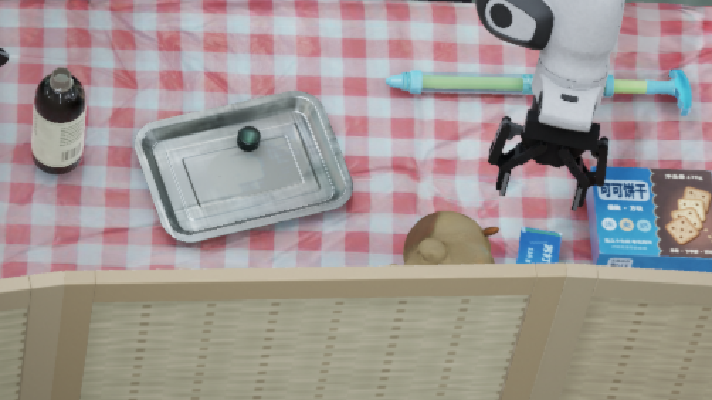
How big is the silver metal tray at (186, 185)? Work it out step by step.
Actual size ≈ 25.2 cm
Edge pixels: (149, 187), (337, 143)
Size in the image = sqrt((337 - 149)^2 + (187 - 143)^2) = 193 px
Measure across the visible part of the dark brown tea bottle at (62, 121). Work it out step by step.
Actual size ≈ 6.4 cm
Edge pixels: (32, 119), (84, 123)
Size in the image = sqrt((84 - 32)^2 + (123 - 119)^2) = 52 px
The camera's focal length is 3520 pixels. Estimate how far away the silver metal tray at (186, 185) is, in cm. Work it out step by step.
Distance from the camera = focal length * actual size / size in the image = 3520 * 25.2 / 193 = 459.6 cm
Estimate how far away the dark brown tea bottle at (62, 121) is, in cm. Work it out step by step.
Distance from the camera = focal length * actual size / size in the image = 3520 * 6.4 / 52 = 433.2 cm
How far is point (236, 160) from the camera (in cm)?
451.3
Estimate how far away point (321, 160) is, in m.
4.532
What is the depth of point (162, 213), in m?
4.435
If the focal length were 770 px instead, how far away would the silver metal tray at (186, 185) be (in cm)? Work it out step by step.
Distance from the camera = focal length * actual size / size in the image = 770 * 25.2 / 193 = 100.5 cm
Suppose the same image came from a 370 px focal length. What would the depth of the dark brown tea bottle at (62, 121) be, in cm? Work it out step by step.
Distance from the camera = focal length * actual size / size in the image = 370 * 6.4 / 52 = 45.5 cm
